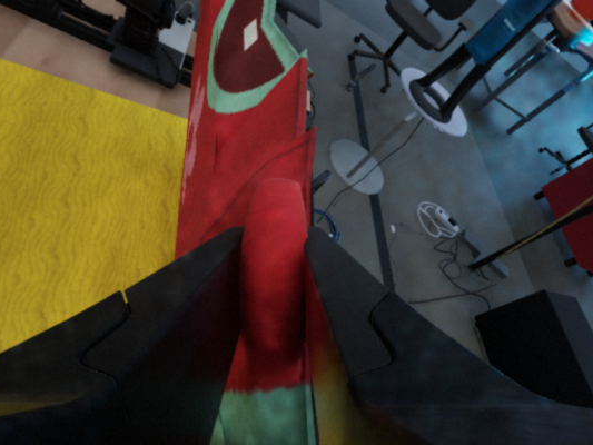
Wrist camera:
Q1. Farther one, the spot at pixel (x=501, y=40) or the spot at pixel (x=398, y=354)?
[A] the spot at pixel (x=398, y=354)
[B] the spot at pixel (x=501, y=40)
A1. [B]

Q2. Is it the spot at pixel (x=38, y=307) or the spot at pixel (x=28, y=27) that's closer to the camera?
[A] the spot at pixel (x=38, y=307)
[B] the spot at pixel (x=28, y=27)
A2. [A]

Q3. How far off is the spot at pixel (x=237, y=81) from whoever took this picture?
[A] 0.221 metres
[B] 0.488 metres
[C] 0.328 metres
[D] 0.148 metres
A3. [A]

